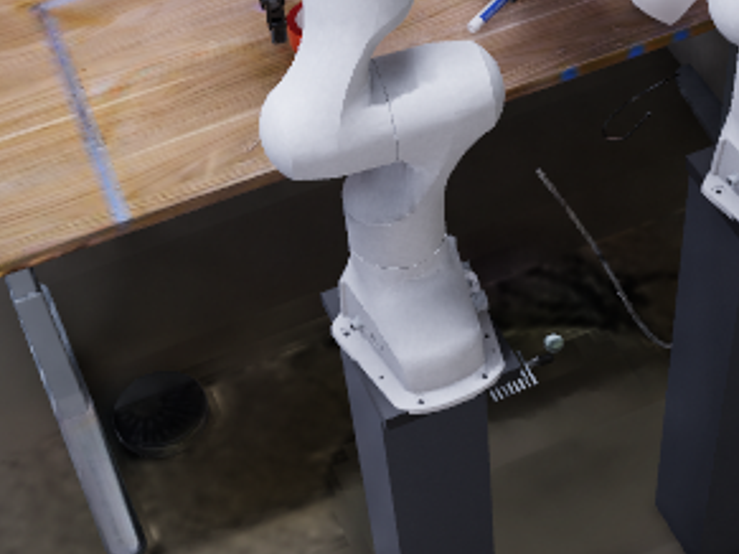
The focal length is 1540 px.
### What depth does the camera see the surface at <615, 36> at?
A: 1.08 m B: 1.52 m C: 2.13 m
C

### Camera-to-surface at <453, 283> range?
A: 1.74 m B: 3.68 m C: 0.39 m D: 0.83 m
A

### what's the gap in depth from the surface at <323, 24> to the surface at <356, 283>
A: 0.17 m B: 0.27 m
B

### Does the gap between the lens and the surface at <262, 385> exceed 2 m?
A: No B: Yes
B

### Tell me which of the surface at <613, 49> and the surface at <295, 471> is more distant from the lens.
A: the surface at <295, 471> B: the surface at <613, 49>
A

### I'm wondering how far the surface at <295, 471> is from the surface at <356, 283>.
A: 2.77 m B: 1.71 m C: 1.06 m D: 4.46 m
C

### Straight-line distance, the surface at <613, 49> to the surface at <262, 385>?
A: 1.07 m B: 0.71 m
A

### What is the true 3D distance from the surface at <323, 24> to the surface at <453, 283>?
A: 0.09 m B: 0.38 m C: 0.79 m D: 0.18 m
B

